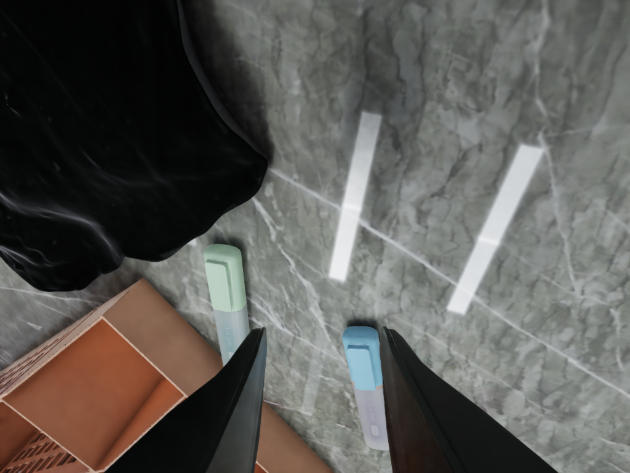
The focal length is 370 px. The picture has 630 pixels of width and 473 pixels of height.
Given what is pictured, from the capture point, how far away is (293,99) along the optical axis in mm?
180

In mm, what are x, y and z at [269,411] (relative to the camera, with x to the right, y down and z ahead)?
(-39, 150, 314)

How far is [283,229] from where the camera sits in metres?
0.220

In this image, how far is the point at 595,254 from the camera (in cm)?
18.0

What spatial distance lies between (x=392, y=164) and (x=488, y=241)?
0.065 meters

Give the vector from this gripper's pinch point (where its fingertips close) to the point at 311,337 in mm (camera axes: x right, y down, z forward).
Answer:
(-5, 21, 116)

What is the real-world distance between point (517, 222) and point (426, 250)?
46mm

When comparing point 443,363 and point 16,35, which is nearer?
point 16,35

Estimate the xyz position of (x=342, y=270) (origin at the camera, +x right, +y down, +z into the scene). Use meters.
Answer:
(0.017, 0.021, 0.224)

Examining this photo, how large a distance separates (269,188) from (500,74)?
125 mm

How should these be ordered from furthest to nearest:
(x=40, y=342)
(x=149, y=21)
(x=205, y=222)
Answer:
(x=40, y=342)
(x=205, y=222)
(x=149, y=21)

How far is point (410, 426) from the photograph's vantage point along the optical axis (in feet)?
0.335

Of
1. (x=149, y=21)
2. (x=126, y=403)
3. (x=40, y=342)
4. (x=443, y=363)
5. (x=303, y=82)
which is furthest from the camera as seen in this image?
(x=40, y=342)

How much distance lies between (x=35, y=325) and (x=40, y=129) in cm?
24.3

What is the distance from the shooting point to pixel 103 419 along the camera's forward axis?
269 mm

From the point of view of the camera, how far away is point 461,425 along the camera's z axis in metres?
0.088

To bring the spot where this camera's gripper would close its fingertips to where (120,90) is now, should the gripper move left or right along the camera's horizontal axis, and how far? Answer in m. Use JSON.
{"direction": "left", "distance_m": 0.092}

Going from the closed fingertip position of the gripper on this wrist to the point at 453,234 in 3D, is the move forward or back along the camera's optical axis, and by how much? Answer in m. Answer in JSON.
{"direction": "forward", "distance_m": 0.050}

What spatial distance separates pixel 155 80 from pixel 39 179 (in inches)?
4.26

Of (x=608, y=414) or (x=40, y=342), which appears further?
(x=40, y=342)

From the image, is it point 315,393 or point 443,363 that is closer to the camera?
point 443,363

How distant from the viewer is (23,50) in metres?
0.171

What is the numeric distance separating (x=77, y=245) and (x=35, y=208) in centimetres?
4.3

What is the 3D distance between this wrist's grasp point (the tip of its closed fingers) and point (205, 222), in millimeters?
116

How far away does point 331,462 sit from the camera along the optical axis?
1.108ft

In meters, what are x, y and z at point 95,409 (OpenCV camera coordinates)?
(-0.160, 0.127, 0.267)

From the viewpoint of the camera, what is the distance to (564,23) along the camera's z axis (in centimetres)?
13.9
